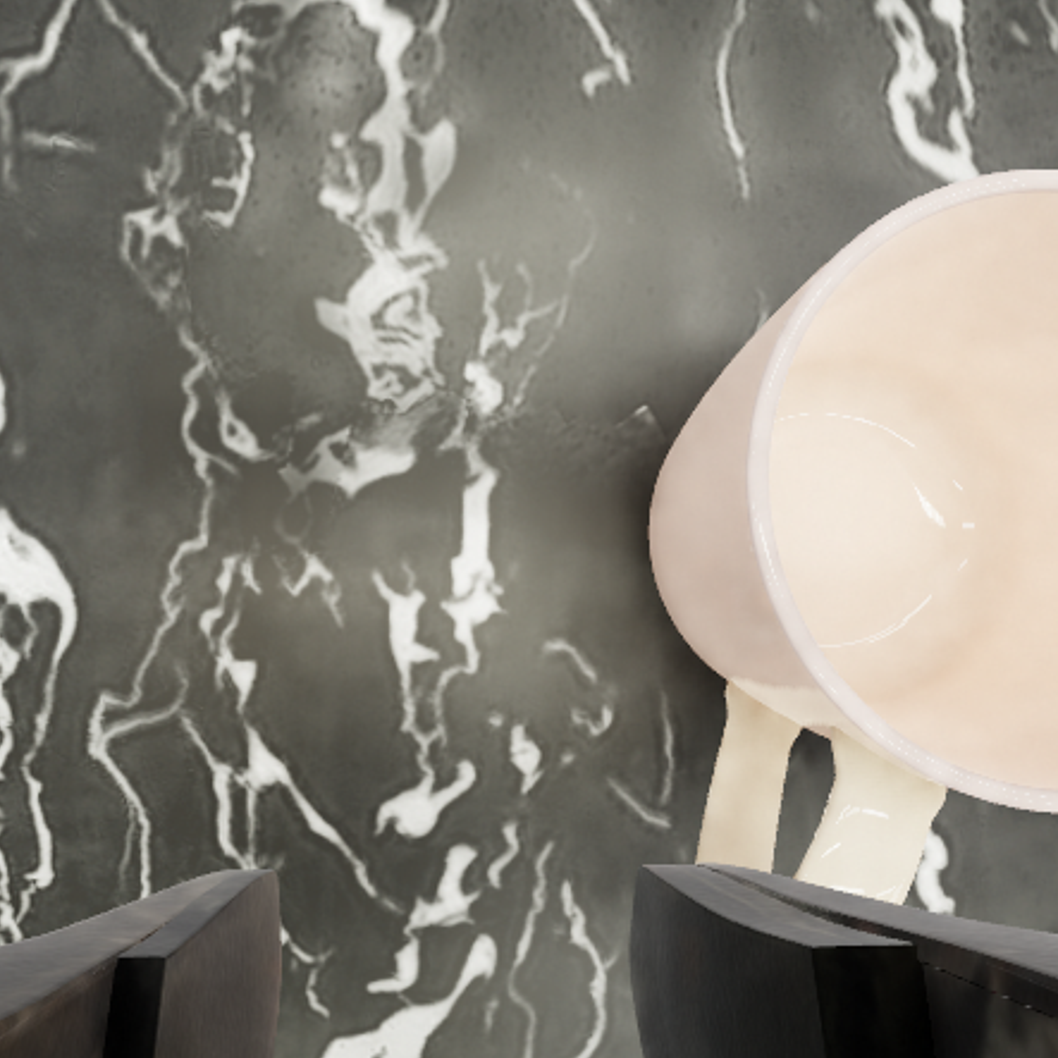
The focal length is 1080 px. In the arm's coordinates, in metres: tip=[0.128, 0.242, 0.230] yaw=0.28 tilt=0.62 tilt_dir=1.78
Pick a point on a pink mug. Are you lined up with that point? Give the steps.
Pink mug: at (985, 400)
Going straight down, the gripper lands at: (405, 707)
Error right in the image ≈ 0.118 m
Error up in the image ≈ 0.064 m
Image right, in the arm's axes = (cos(yaw), sin(yaw)) = (cos(0.28), sin(0.28)) = (0.961, 0.276)
Image up, in the arm's axes = (-sin(yaw), cos(yaw)) = (-0.276, 0.961)
Move = error right × image right + error up × image up = 0.118 × (0.961, 0.276) + 0.064 × (-0.276, 0.961) = (0.096, 0.094) m
Goal = tip + move = (0.128, 0.242) + (0.096, 0.094) = (0.224, 0.336) m
Distance to move = √(0.096² + 0.094²) = 0.134 m
Lined up (within 0.02 m)? 0.134 ≥ 0.02, so no
